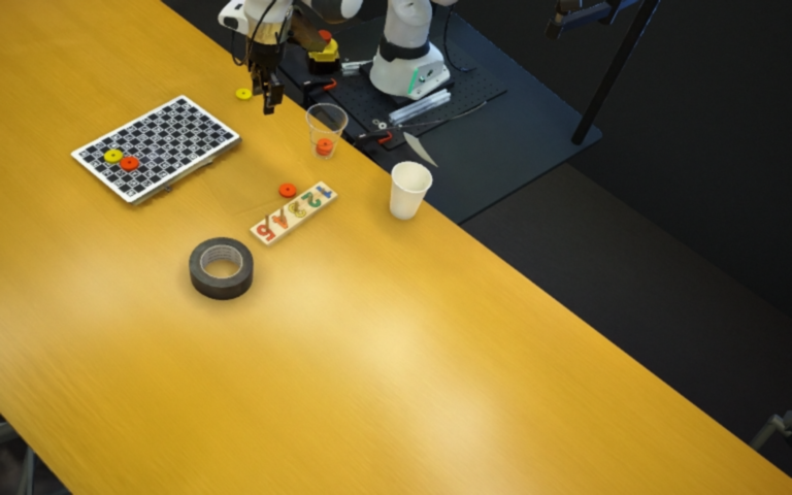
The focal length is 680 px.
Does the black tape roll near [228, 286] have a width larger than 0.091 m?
Yep.
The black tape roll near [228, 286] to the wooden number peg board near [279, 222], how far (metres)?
0.2
